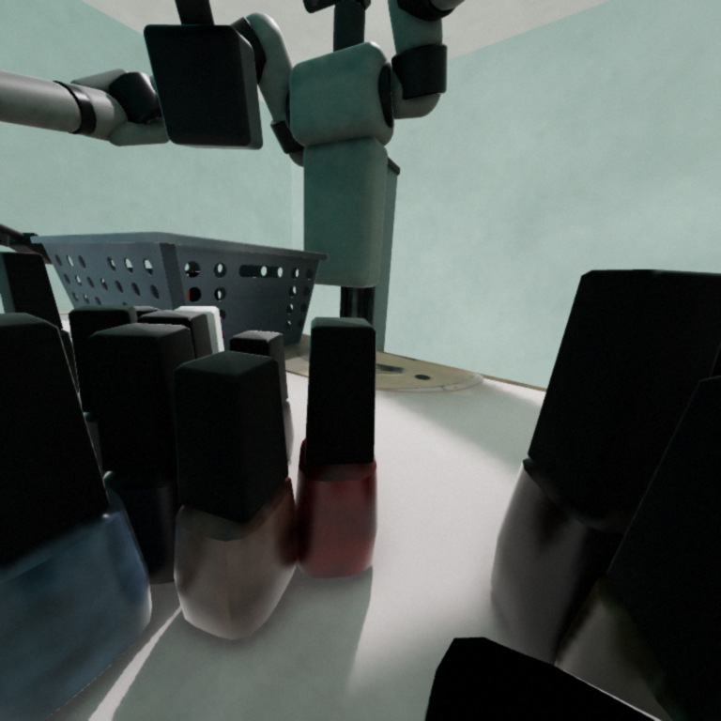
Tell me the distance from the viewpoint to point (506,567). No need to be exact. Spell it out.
eight centimetres
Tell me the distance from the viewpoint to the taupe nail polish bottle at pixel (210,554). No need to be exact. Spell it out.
seven centimetres
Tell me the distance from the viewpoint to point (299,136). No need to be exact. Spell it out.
sixty-one centimetres
